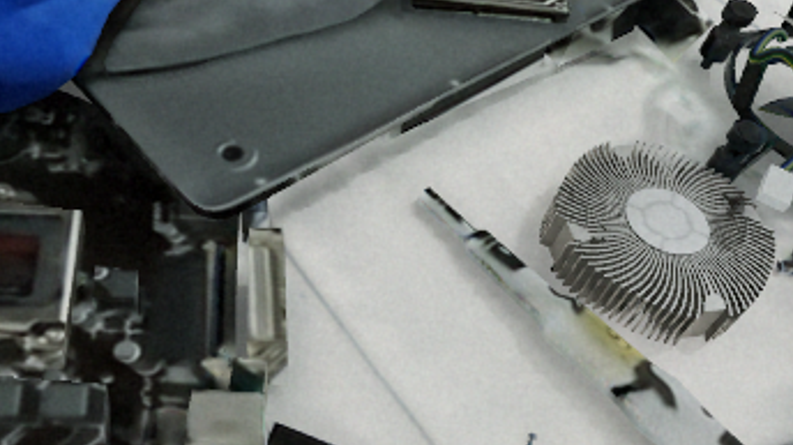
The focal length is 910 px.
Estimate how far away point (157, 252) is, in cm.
33.5
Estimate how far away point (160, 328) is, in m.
0.31
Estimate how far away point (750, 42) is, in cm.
41.9
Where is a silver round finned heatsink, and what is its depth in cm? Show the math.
Location: (706, 222)
Endpoints: (558, 188), (758, 297)
Size in pixels = √((758 − 558)² + (297 − 188)²) = 228 px
True size ≈ 8.3 cm
Depth = focal length × true size / size in pixels = 910 × 8.3 / 228 = 33.1 cm
